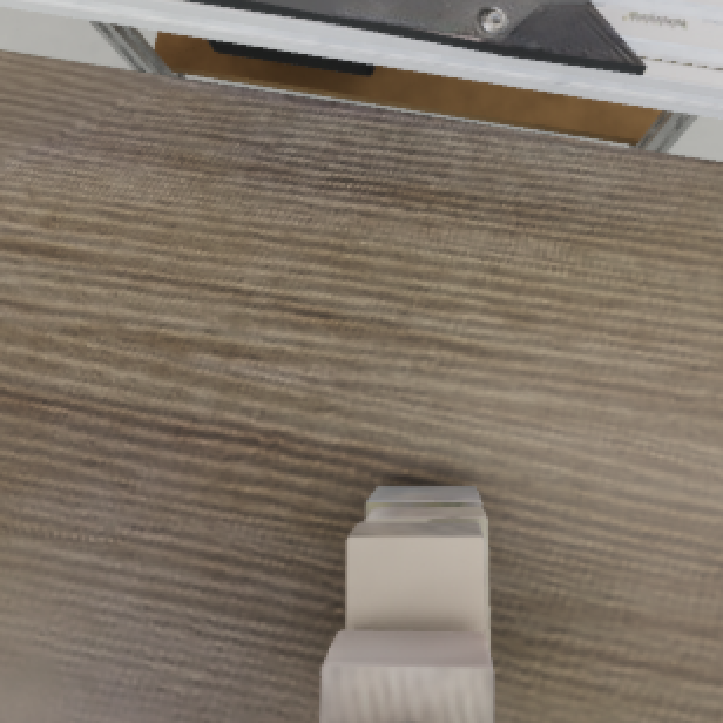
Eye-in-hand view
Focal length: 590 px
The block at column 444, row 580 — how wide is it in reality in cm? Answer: Around 2.9 cm across.
